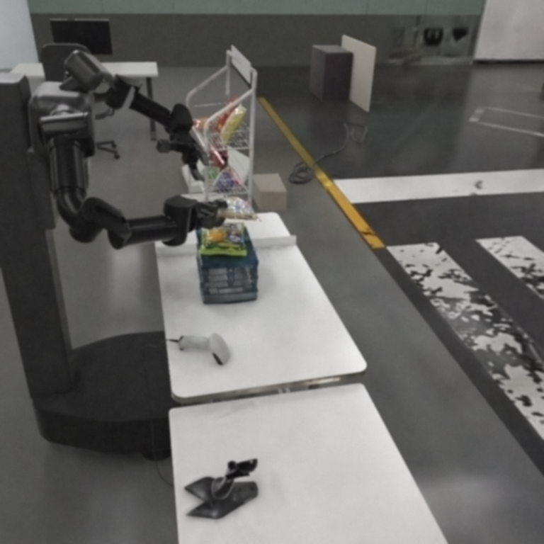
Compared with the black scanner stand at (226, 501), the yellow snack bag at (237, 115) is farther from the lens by 1.68 metres.
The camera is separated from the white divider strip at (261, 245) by 2.33 metres.
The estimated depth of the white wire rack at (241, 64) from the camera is 2.99 metres.
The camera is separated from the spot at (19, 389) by 2.61 metres.
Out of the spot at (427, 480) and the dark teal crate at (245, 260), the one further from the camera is the spot at (427, 480).
